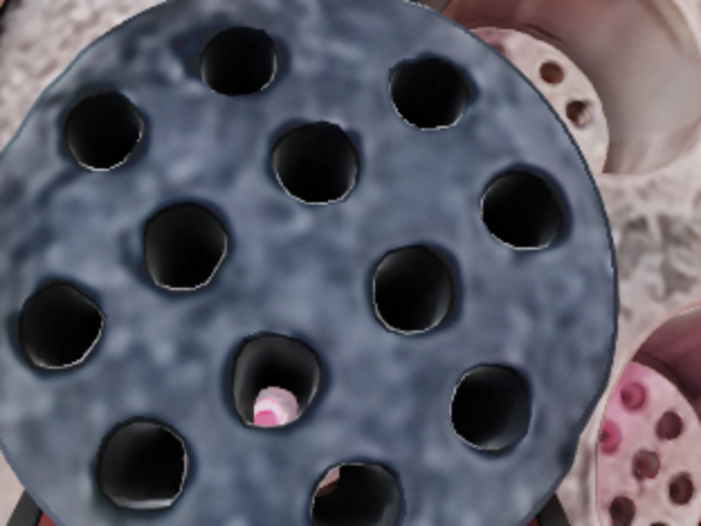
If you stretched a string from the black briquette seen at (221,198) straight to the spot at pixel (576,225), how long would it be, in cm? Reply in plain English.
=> Taking depth into account, the black briquette seen at (221,198) and the spot at pixel (576,225) are 5.4cm apart.
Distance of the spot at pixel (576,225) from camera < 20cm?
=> Yes.
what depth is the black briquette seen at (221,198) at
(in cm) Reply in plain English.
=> The distance between the lens and the black briquette seen at (221,198) is 10.1cm.
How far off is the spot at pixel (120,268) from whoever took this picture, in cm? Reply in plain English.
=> Measured from the camera, the spot at pixel (120,268) is 9.6cm away.
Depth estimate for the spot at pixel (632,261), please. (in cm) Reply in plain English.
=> The range from the camera to the spot at pixel (632,261) is 21.2cm.
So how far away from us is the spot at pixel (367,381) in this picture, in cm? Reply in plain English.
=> From the lens, the spot at pixel (367,381) is about 9.6cm away.
